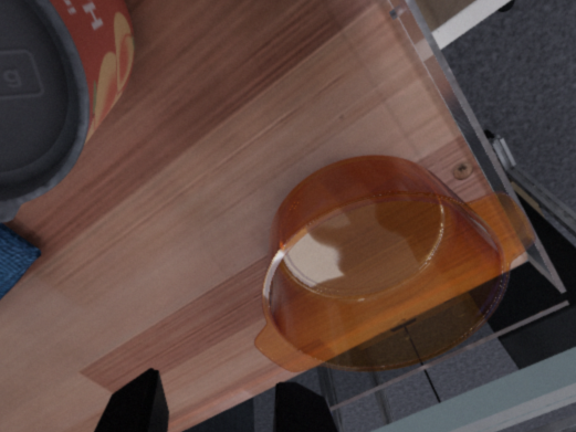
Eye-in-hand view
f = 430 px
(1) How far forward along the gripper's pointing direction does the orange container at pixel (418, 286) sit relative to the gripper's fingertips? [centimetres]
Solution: Still 7.3 centimetres.
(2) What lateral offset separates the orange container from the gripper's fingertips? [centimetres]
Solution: It comes to 8.5 centimetres right.
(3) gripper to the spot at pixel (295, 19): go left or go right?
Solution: From what I can see, right.
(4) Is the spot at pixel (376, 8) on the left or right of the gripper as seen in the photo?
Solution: Right, as far as I can tell.
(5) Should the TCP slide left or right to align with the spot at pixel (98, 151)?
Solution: Left.
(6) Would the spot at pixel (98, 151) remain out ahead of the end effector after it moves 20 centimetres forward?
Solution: No.
